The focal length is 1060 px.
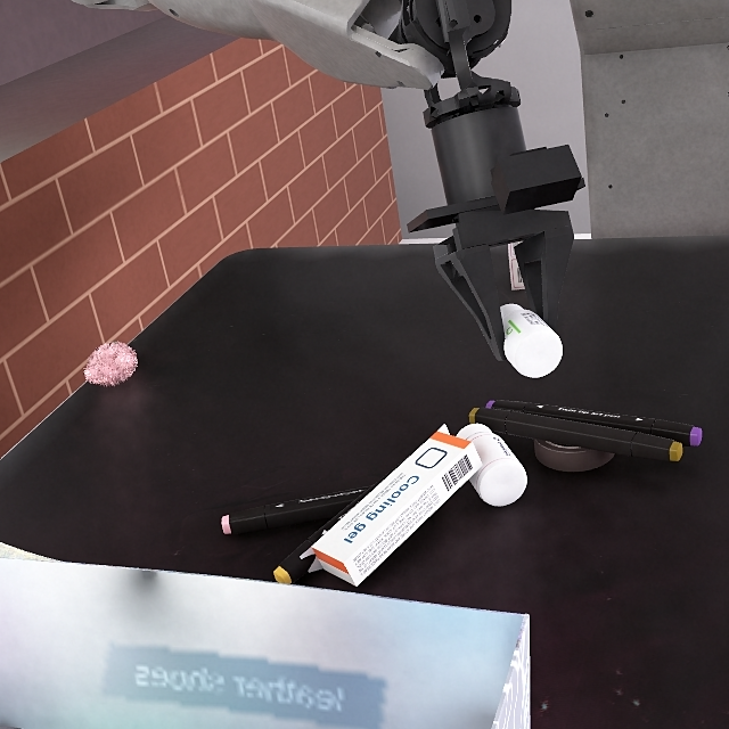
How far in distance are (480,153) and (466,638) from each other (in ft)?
1.03

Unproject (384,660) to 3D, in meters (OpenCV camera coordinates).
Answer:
(0.009, 0.136, 0.491)

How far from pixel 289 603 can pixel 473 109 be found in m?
0.33

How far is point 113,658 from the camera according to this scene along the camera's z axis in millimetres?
546

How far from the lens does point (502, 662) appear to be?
468 millimetres

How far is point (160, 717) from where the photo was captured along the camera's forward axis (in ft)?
1.80

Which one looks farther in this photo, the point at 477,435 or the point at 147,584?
the point at 477,435

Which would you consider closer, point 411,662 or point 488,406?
point 411,662

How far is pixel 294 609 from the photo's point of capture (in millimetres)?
501

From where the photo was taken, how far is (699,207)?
1104 mm

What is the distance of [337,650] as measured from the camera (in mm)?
499

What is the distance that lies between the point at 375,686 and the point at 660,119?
2.493 ft

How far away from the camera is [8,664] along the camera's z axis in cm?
57.0

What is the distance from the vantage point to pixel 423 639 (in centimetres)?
47.9

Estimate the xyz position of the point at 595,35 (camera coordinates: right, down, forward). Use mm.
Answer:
(225, -321, 1041)

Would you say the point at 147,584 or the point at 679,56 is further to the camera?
the point at 679,56

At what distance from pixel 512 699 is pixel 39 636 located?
0.876 ft
